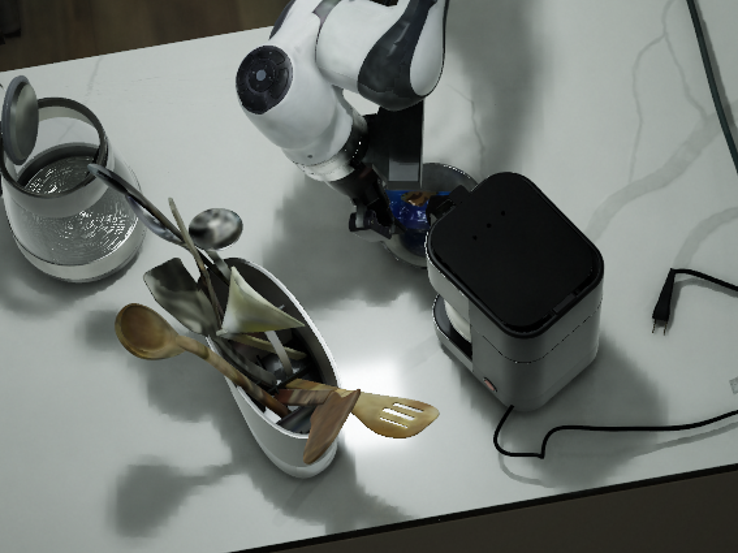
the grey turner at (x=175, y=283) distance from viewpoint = 271 cm.
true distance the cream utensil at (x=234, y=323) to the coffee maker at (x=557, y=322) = 36 cm.
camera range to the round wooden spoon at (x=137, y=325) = 259 cm.
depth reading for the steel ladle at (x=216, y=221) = 270 cm.
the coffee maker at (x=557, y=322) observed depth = 258 cm.
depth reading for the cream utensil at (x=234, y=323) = 270 cm.
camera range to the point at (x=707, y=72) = 288 cm.
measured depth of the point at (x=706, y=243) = 286 cm.
